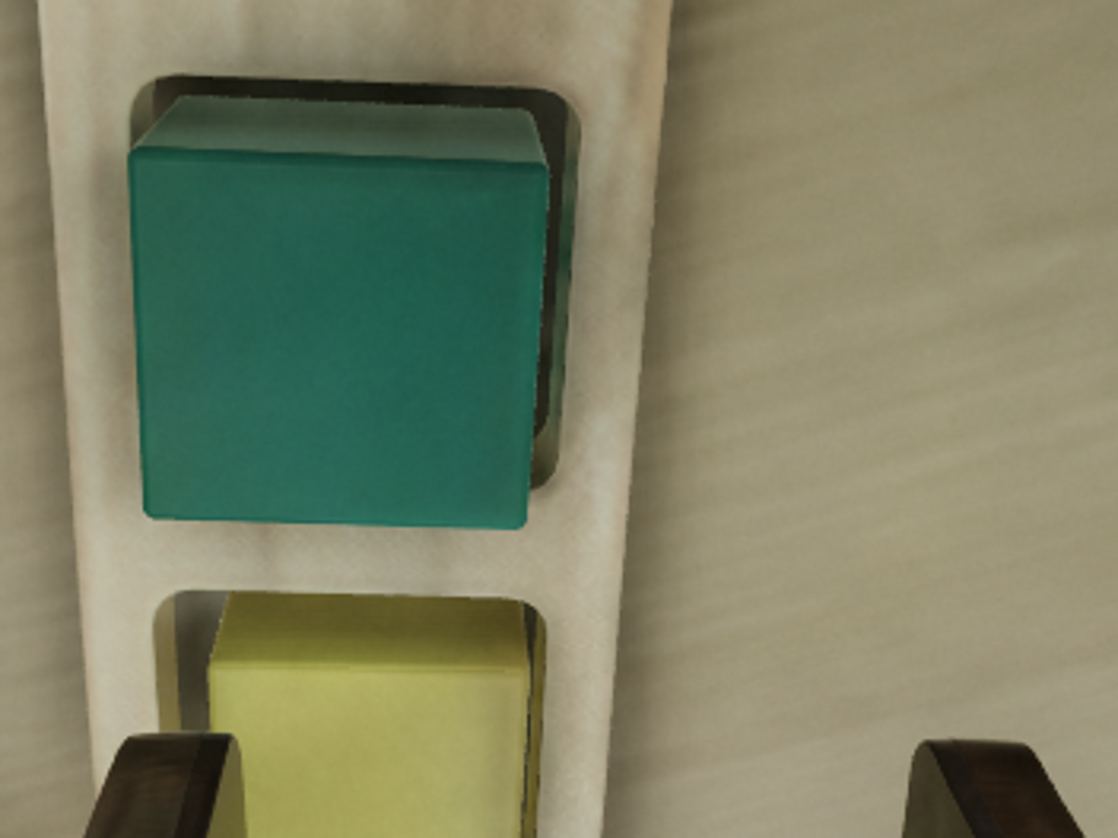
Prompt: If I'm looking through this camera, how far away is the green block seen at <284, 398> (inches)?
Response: 4.9 in

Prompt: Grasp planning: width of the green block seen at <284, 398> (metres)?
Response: 0.034 m

